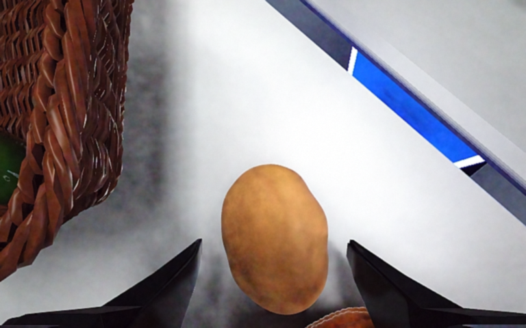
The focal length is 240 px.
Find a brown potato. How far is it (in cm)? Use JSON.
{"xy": [285, 227], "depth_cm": 11.9}
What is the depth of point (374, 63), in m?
0.223
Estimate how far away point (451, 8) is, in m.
0.208
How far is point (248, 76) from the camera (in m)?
0.217
